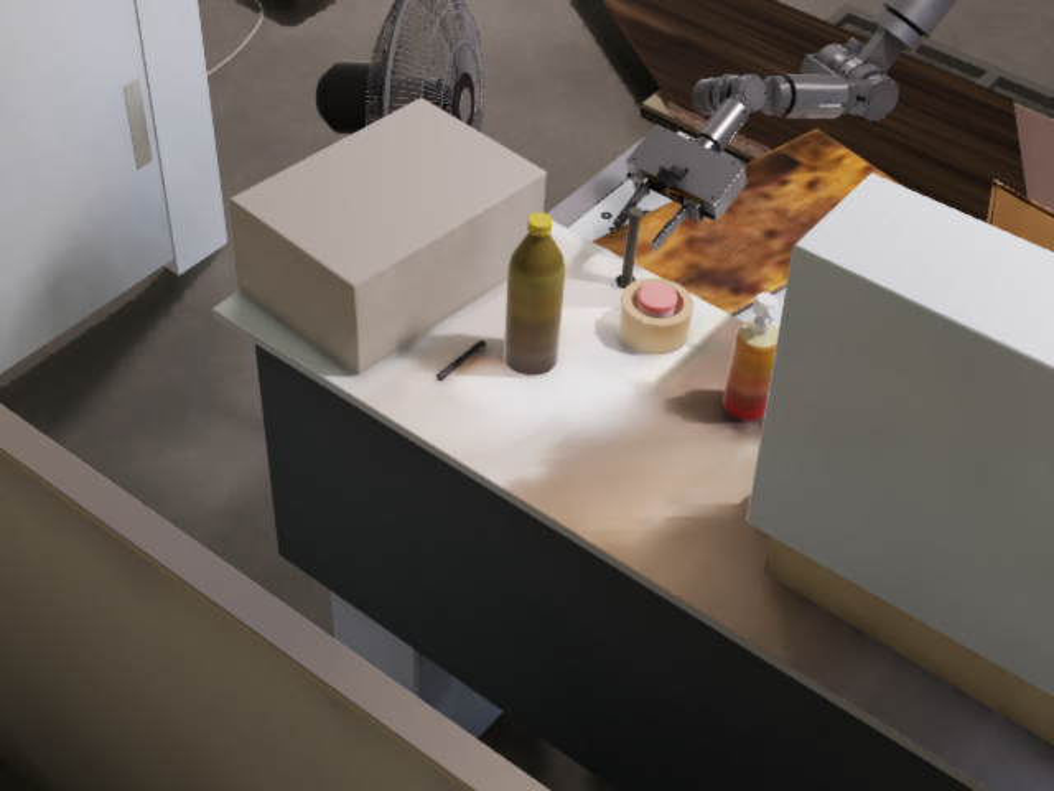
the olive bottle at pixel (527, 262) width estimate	8 cm
